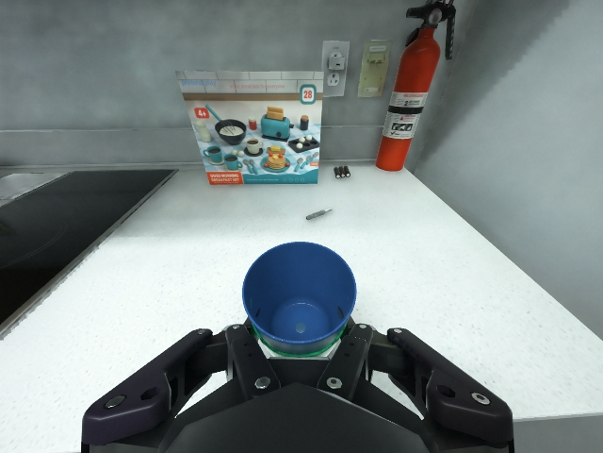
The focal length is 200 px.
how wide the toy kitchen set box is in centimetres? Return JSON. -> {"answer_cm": 28.4}
